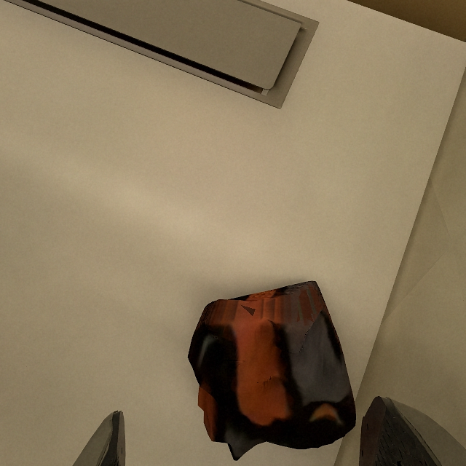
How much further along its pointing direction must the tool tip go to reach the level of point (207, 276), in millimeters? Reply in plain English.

In the gripper's forward direction, the gap from the tips to point (207, 276) measures 137 millimeters.

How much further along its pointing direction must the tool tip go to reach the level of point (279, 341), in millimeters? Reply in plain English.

In the gripper's forward direction, the gap from the tips to point (279, 341) measures 45 millimeters.

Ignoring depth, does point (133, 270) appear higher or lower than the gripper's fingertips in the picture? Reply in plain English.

Point (133, 270) is higher in the picture.

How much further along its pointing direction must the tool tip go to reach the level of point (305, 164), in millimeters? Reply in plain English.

In the gripper's forward direction, the gap from the tips to point (305, 164) measures 183 millimeters.

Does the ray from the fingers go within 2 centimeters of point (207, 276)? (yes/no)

No

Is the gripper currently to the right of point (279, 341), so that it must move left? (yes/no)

No

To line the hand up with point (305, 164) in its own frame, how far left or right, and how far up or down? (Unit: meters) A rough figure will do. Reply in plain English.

Aligning the claw with point (305, 164) in the gripper's frame takes 0.08 meters to the right and 0.12 meters up.

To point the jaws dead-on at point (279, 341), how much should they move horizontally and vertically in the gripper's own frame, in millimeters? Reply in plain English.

In the end effector's frame, pointing the fingers straight at point (279, 341) calls for a shift of 27 millimeters to the right and 10 millimeters down.

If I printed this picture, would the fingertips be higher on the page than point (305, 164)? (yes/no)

No.

